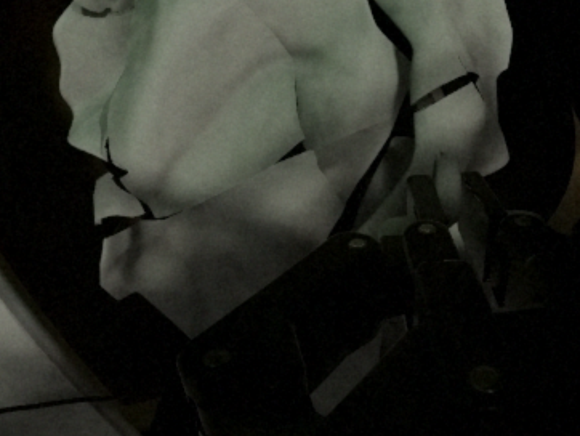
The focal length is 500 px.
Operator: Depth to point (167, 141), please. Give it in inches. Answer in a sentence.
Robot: The range from the camera to point (167, 141) is 9.0 inches.
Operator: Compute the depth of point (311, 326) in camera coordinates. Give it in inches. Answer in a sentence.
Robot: Along the camera's viewing axis, point (311, 326) is 4.1 inches out.
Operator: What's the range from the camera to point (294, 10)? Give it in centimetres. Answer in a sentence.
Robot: The distance from the camera to point (294, 10) is 23.1 centimetres.
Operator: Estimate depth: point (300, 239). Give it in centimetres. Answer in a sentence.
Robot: Point (300, 239) sits 23.2 centimetres from the camera.
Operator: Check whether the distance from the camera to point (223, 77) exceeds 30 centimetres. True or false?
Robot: False
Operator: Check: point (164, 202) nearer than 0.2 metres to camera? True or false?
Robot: False
